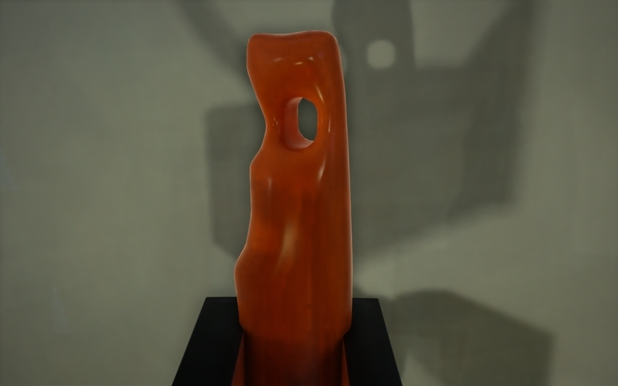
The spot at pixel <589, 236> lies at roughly 11.6 cm from the camera.
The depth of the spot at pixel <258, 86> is 7.2 cm.
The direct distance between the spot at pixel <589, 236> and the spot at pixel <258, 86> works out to 8.3 cm.
